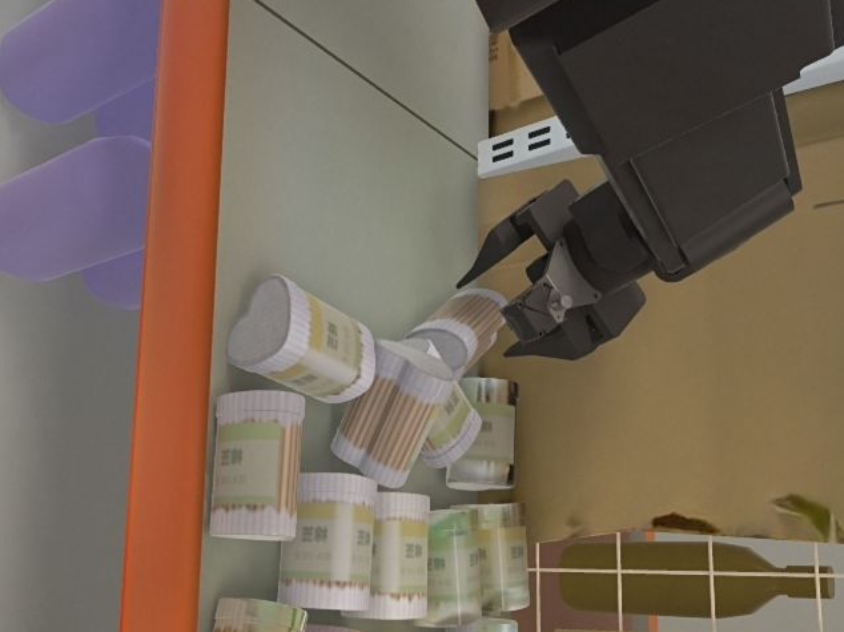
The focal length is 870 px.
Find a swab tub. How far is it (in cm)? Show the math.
Position in the image: (485, 305)
Opposite edges: (450, 300), (490, 345)
Span in the image = sqrt((490 - 450)^2 + (345 - 300)^2) = 60 px
Real span ≈ 4.6 cm
Distance from the camera = focal length * real span / span in the image = 870 * 4.6 / 60 = 66.7 cm
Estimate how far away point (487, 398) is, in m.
0.626
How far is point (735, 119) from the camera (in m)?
0.369
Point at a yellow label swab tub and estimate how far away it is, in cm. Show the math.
Position in the image: (333, 355)
Opposite edges: (306, 394), (346, 315)
Span in the image = sqrt((346 - 306)^2 + (394 - 315)^2) = 89 px
Real span ≈ 5.2 cm
Distance from the camera = focal length * real span / span in the image = 870 * 5.2 / 89 = 50.8 cm
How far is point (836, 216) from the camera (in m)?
0.569
